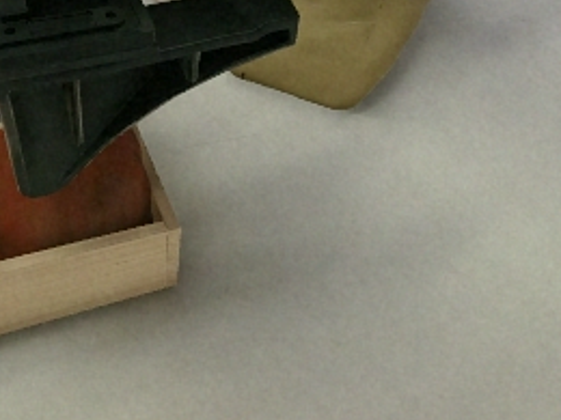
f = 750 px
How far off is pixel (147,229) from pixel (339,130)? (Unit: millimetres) 170mm
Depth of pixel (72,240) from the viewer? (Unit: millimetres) 333mm
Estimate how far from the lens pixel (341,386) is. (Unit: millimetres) 355mm
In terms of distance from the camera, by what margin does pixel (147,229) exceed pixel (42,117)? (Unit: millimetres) 59mm
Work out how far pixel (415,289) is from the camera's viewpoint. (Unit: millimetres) 396mm
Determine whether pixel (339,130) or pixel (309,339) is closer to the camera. pixel (309,339)
